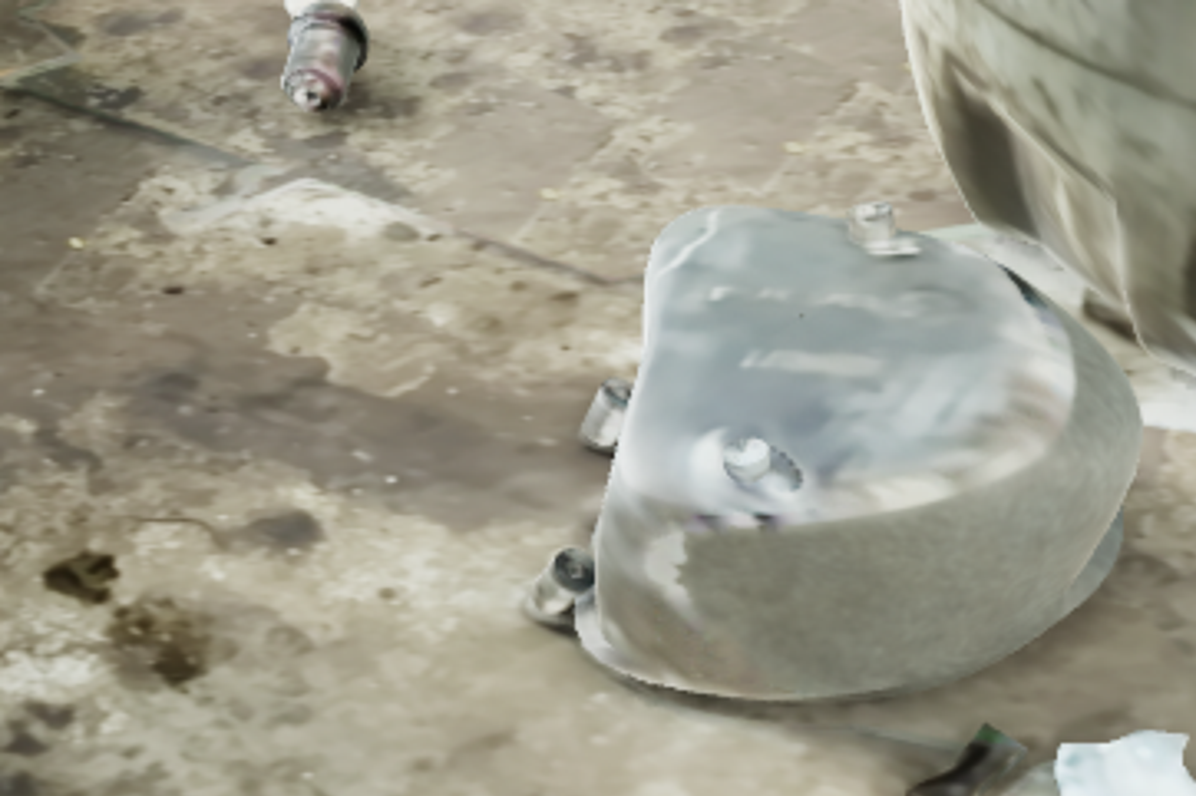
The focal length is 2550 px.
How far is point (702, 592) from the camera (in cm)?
73.7
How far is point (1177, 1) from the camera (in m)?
0.770
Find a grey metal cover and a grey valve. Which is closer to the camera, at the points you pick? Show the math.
Grey metal cover: at (883, 431), depth ≈ 72.8 cm
Grey valve: at (315, 77), depth ≈ 98.0 cm
Compare the depths: 72.8 < 98.0
Closer: grey metal cover
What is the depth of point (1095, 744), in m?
0.737
